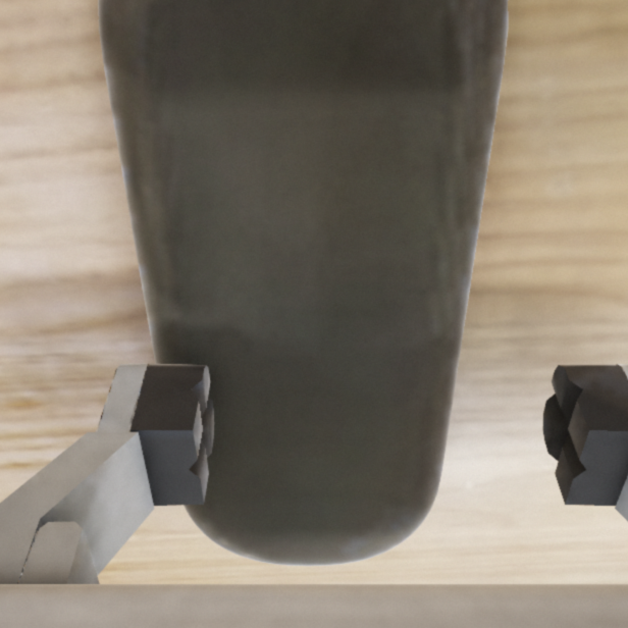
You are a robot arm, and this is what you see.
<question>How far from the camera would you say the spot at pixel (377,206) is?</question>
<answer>About 12.3cm from the camera.</answer>
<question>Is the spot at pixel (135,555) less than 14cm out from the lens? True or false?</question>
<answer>False.</answer>
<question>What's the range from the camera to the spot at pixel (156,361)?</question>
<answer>Approximately 15.1cm.</answer>
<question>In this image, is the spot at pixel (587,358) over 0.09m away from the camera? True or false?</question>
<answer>True.</answer>
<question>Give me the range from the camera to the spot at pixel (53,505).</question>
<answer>That's 9.8cm.</answer>
